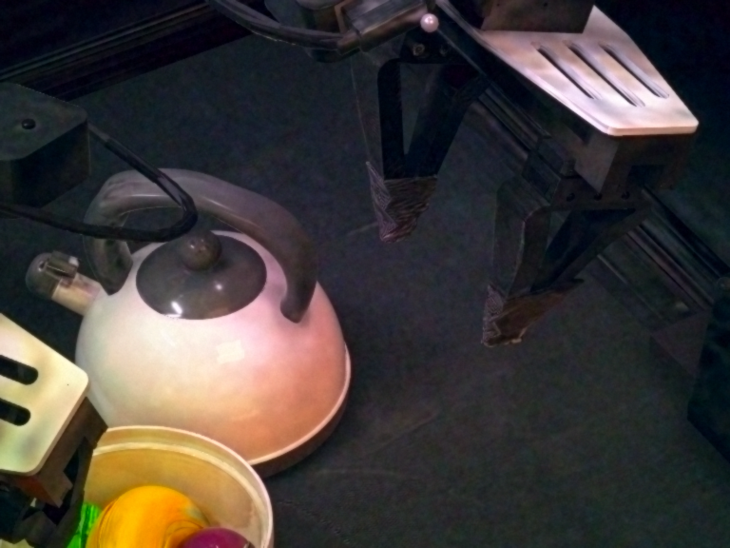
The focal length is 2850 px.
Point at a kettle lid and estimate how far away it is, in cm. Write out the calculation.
Location: (174, 284)
Edges: (146, 304), (255, 250)
Apparent size = sqrt((255 - 146)^2 + (304 - 250)^2) = 122 px
Real size: about 5.6 cm
Depth = focal length * real size / apparent size = 2850 * 5.6 / 122 = 130.8 cm
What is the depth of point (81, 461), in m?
1.038
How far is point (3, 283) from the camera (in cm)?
135.6
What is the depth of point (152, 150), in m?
1.428
